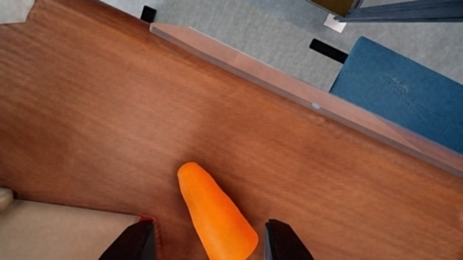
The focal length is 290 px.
To bring the tool in line with pixel (78, 23), nudge it left.
The left/right displacement of pixel (280, 141) relative to the tool tip is 38 mm right.
The move that takes the tool tip to pixel (215, 153), in its own frame, is 1 mm right, 33 mm up and 35 mm forward.
In the pointing direction, the distance still to close between the jaws and pixel (280, 141) is 31 mm.
Looking down the gripper's axis, the fingertips are behind pixel (78, 23) by 31 mm.
